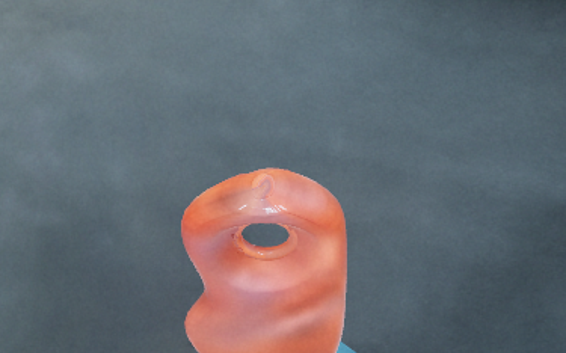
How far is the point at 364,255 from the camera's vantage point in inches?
12.60

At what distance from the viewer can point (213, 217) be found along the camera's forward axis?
0.490ft

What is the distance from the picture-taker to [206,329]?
0.593 ft

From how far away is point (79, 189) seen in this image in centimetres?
31.6

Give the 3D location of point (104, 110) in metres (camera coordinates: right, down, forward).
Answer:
(-0.056, -0.021, 0.317)

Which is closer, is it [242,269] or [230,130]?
[242,269]

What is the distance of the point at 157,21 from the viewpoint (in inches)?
12.58

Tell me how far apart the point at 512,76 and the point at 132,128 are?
0.401ft

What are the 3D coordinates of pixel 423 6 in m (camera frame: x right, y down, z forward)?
(0.045, -0.054, 0.325)

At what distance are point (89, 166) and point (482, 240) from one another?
0.126 metres

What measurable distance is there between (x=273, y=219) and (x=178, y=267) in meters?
0.173

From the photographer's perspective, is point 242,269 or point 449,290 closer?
point 242,269

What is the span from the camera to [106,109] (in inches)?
12.49

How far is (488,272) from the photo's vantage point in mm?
322

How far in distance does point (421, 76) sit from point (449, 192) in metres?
0.038

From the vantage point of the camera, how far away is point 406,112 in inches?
12.71
